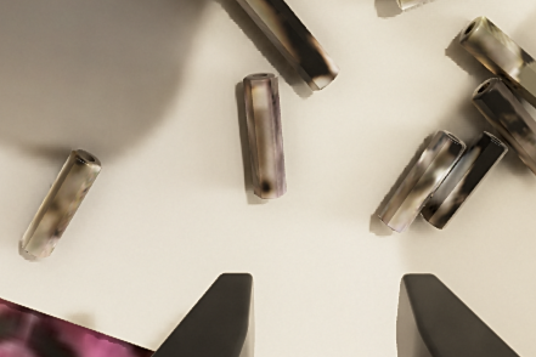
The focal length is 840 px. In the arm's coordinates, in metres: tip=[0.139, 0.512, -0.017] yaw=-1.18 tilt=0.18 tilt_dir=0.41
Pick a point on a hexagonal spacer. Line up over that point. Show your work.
Hexagonal spacer: at (265, 97)
Where the gripper would land: (313, 161)
Gap right in the image ≈ -0.010 m
Gap up in the image ≈ 0.014 m
Image right, in the arm's axes = (cos(yaw), sin(yaw)) = (cos(-1.18), sin(-1.18)) = (0.381, -0.925)
Image up, in the arm's axes = (-sin(yaw), cos(yaw)) = (0.925, 0.381)
Move = gap right × image right + gap up × image up = -0.010 × (0.381, -0.925) + 0.014 × (0.925, 0.381) = (0.009, 0.015) m
New position = tip + move = (0.139, 0.512) + (0.009, 0.015) = (0.148, 0.527) m
Distance to move = √(0.009² + 0.015²) = 0.017 m
Lined up already (within 0.02 m)? 0.017 < 0.02, so yes
